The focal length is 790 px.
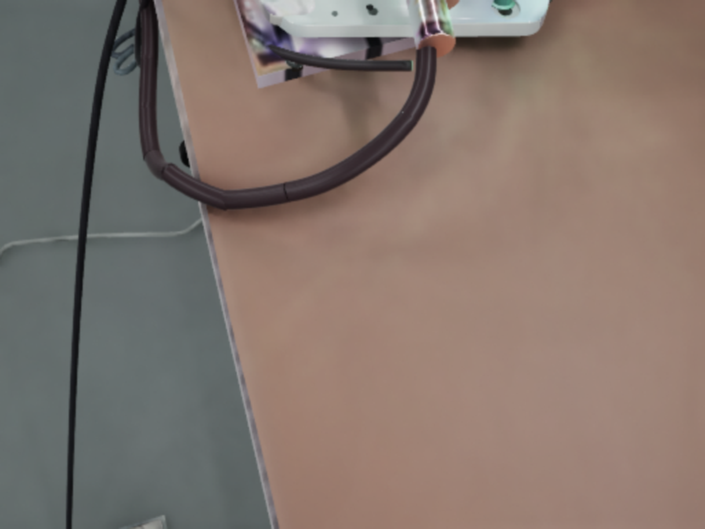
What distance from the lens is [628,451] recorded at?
370 millimetres

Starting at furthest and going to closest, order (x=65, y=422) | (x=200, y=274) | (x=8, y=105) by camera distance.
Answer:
(x=8, y=105) > (x=200, y=274) > (x=65, y=422)

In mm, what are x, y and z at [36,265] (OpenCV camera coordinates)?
(-475, 1, 1189)

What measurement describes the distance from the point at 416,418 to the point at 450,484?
0.03m

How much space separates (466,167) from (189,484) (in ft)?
2.55

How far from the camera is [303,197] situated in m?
0.39

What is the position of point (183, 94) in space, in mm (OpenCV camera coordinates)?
(-94, -94, 439)

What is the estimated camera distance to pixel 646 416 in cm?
37.8

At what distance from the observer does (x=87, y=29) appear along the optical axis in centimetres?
139.4

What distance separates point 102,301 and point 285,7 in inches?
32.63

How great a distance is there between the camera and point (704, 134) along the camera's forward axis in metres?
0.46

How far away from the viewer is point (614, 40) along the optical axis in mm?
484

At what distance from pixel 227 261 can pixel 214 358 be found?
2.547 ft

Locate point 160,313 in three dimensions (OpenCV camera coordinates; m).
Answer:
(-0.285, 0.072, 1.172)

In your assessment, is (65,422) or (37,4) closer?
(65,422)

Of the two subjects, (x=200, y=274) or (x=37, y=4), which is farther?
(x=37, y=4)

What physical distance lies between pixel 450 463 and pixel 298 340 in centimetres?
9.2

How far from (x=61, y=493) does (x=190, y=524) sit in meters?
0.18

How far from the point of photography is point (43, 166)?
126.5cm

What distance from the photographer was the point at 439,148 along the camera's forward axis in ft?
1.44

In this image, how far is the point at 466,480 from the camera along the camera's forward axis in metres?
0.36

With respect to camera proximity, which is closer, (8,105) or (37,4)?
(8,105)

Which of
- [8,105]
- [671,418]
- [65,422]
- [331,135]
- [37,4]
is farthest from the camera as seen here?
[37,4]
